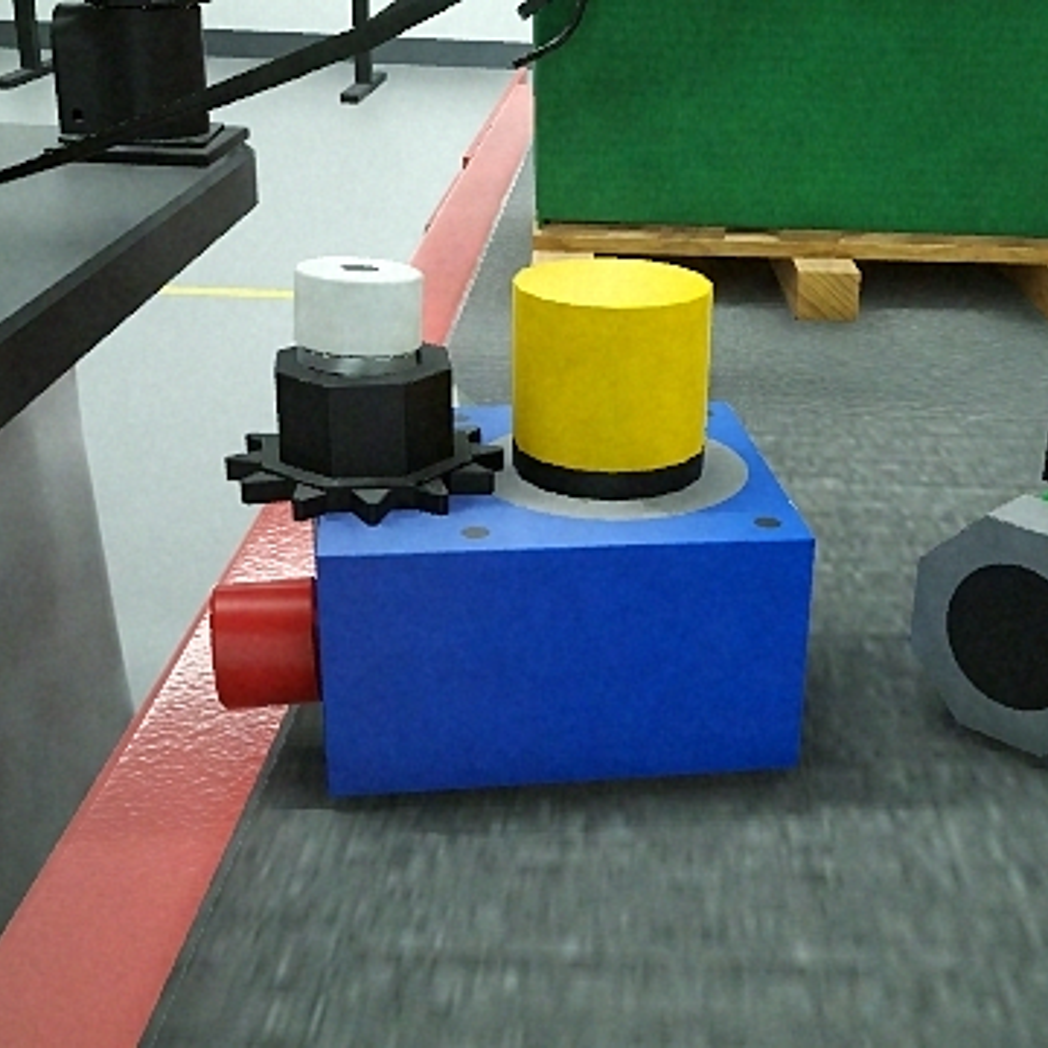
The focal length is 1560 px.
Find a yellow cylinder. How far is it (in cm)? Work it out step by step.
Position in the image: (606, 353)
Endpoints: (513, 379), (706, 379)
Size in the image = 706 − 513 = 193 px
Real size ≈ 4.1 cm
Distance = focal length × real size / size in the image = 1560 × 4.1 / 193 = 33.1 cm
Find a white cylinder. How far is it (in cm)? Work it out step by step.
Position in the image: (379, 312)
Endpoints: (294, 315), (421, 315)
Size in the image = 421 − 294 = 127 px
Real size ≈ 2.5 cm
Distance = focal length × real size / size in the image = 1560 × 2.5 / 127 = 30.7 cm
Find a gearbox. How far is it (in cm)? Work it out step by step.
Position in the image: (548, 679)
Endpoints: (317, 595), (811, 566)
Size in the image = √((811 − 317)² + (595 − 566)²) = 495 px
Real size ≈ 9.8 cm
Distance = focal length × real size / size in the image = 1560 × 9.8 / 495 = 30.9 cm
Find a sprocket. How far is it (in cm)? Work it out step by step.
Position in the image: (394, 464)
Endpoints: (244, 440), (479, 430)
Size in the image = √((479 − 244)² + (440 − 430)²) = 235 px
Real size ≈ 5.1 cm
Distance = focal length × real size / size in the image = 1560 × 5.1 / 235 = 33.9 cm
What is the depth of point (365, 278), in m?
0.313
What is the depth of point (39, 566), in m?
0.916
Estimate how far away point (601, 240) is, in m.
0.668
